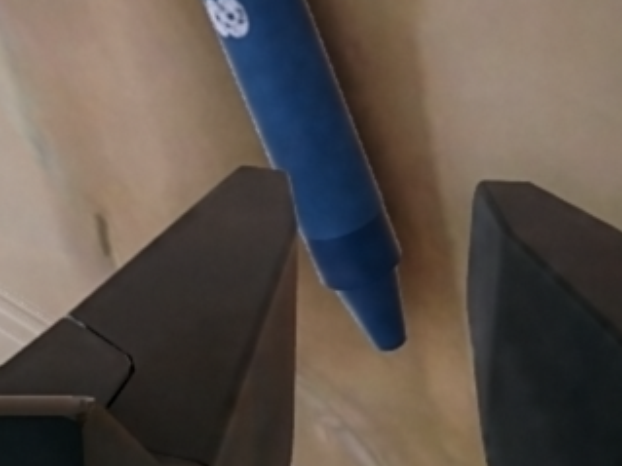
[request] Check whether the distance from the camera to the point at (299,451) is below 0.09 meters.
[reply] No.
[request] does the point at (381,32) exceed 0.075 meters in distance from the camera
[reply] Yes.
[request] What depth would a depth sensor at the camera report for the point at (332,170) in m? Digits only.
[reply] 0.128
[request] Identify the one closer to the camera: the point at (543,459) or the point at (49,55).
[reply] point at (543,459)
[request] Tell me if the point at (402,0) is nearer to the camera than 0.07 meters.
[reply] No.
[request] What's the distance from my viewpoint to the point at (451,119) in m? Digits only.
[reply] 0.130
